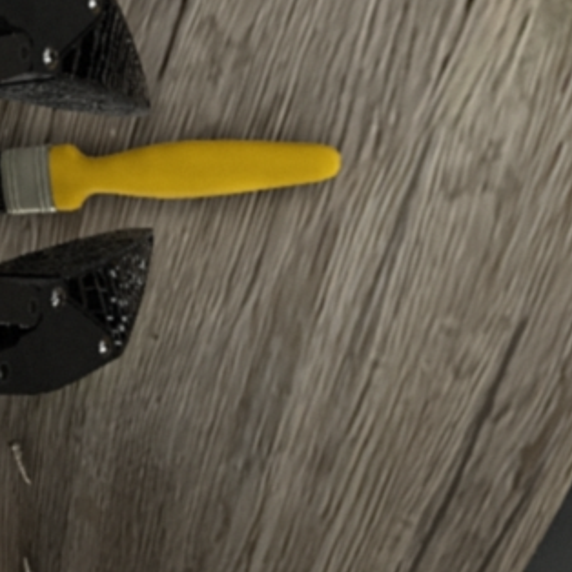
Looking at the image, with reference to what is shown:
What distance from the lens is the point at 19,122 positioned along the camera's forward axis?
0.251 meters

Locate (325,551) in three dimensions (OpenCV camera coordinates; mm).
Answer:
(14, 106, 241)

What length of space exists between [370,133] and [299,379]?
0.090 meters

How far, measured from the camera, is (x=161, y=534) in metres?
0.267

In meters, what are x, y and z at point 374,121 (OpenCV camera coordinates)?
(0.028, -0.054, 0.203)

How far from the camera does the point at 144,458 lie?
261 millimetres

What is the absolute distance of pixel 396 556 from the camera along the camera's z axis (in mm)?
232

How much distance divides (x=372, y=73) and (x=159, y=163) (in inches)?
3.14

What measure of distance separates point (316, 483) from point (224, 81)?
0.497ft

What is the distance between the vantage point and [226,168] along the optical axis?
213 millimetres

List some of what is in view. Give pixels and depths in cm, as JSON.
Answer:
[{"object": "yellow handled brush", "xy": [61, 166], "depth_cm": 23.2}]

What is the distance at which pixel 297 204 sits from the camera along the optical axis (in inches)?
8.54

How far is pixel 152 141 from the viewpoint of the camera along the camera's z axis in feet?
0.758

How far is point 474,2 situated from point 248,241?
112 millimetres

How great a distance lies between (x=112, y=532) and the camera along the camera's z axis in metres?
0.277
